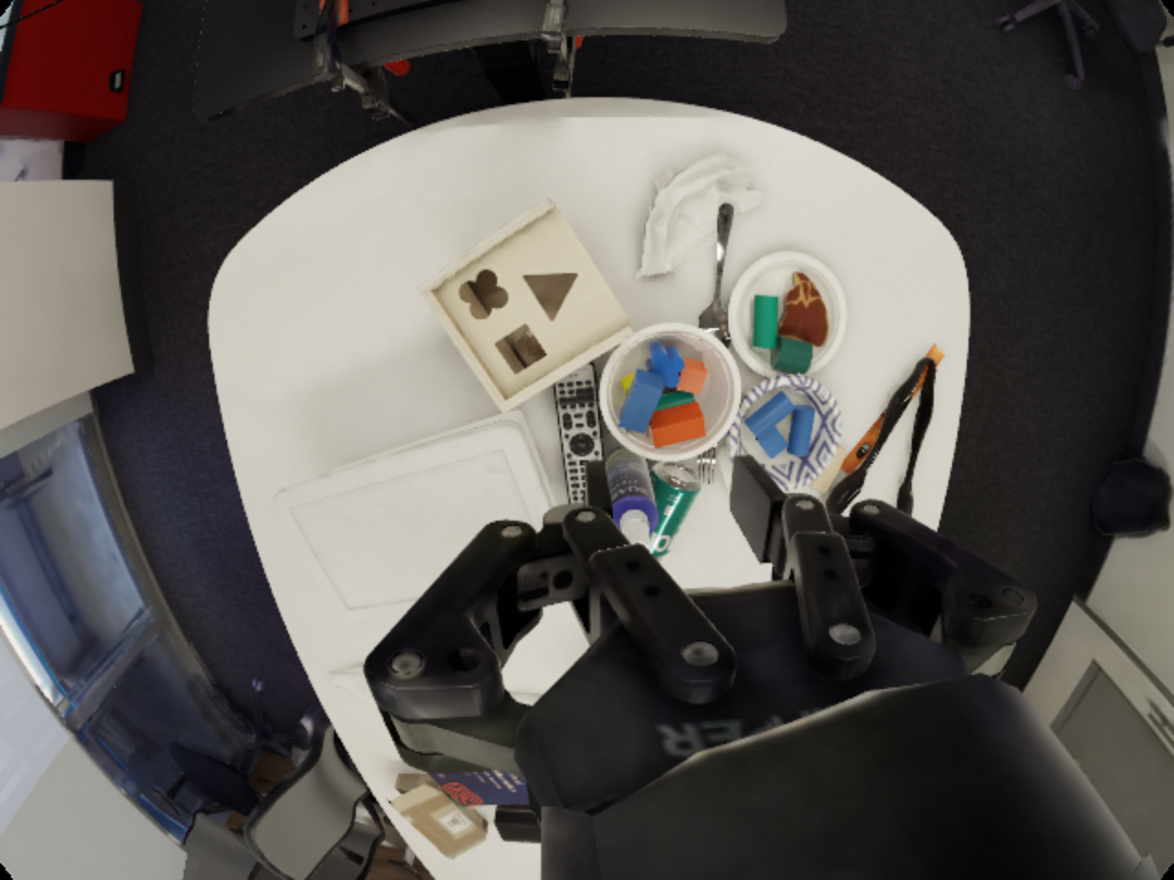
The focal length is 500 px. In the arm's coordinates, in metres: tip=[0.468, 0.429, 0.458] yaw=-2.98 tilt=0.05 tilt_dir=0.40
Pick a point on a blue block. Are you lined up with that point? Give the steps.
Blue block: pixel (644, 380)
Going straight down, the gripper lands at: (617, 321)
Offset right in the image ≈ 0.024 m
Offset up in the image ≈ -0.052 m
Image right, in the arm's axes = (cos(yaw), sin(yaw)) = (cos(-2.98), sin(-2.98)) = (-0.987, -0.161)
Image up, in the arm's axes = (-sin(yaw), cos(yaw)) = (0.161, -0.987)
Move = offset right · image right + offset up · image up = 0.024 · (-0.987, -0.161) + (-0.052) · (0.161, -0.987) = (-0.032, 0.047) m
New position = tip + move = (0.468, 0.429) + (-0.032, 0.047) = (0.436, 0.476) m
Distance to move = √((-0.032)² + 0.047²) = 0.057 m
Lined up (within 0.02 m)? 0.057 ≥ 0.02, so no
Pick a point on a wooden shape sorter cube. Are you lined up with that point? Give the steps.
Wooden shape sorter cube: pixel (573, 314)
Going straight down, the gripper lands at: (617, 321)
Offset right in the image ≈ -0.044 m
Offset up in the image ≈ 0.025 m
Image right, in the arm's axes = (cos(yaw), sin(yaw)) = (cos(-2.98), sin(-2.98)) = (-0.987, -0.161)
Image up, in the arm's axes = (-sin(yaw), cos(yaw)) = (0.161, -0.987)
Move = offset right · image right + offset up · image up = -0.044 · (-0.987, -0.161) + 0.025 · (0.161, -0.987) = (0.047, -0.018) m
New position = tip + move = (0.468, 0.429) + (0.047, -0.018) = (0.515, 0.411) m
Distance to move = √(0.047² + (-0.018)²) = 0.050 m
Lined up (within 0.02 m)? 0.050 ≥ 0.02, so no
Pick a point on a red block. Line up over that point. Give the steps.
Red block: pixel (686, 422)
Going straight down, the gripper lands at: (617, 321)
Offset right in the image ≈ 0.072 m
Offset up in the image ≈ -0.101 m
Image right, in the arm's axes = (cos(yaw), sin(yaw)) = (cos(-2.98), sin(-2.98)) = (-0.987, -0.161)
Image up, in the arm's axes = (-sin(yaw), cos(yaw)) = (0.161, -0.987)
Move = offset right · image right + offset up · image up = 0.072 · (-0.987, -0.161) + (-0.101) · (0.161, -0.987) = (-0.087, 0.088) m
New position = tip + move = (0.468, 0.429) + (-0.087, 0.088) = (0.381, 0.517) m
Distance to move = √((-0.087)² + 0.088²) = 0.124 m
Lined up to begin with (within 0.02 m)? 0.124 ≥ 0.02, so no
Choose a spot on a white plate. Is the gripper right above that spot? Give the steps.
White plate: pixel (767, 275)
Going straight down, the gripper lands at: (617, 321)
Offset right in the image ≈ 0.175 m
Offset up in the image ≈ 0.058 m
Image right, in the arm's axes = (cos(yaw), sin(yaw)) = (cos(-2.98), sin(-2.98)) = (-0.987, -0.161)
Image up, in the arm's axes = (-sin(yaw), cos(yaw)) = (0.161, -0.987)
Move = offset right · image right + offset up · image up = 0.175 · (-0.987, -0.161) + 0.058 · (0.161, -0.987) = (-0.163, -0.085) m
New position = tip + move = (0.468, 0.429) + (-0.163, -0.085) = (0.305, 0.344) m
Distance to move = √((-0.163)² + (-0.085)²) = 0.184 m
Lined up (within 0.02 m)? 0.184 ≥ 0.02, so no
